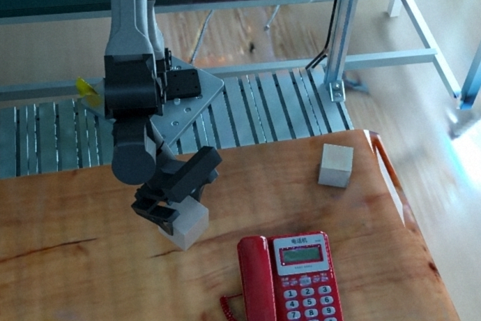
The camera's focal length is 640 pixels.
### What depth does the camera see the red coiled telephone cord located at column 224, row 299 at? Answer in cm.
Roughly 111.9cm from the viewpoint.

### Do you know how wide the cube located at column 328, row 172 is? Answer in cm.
Around 6.1cm, I'd say.

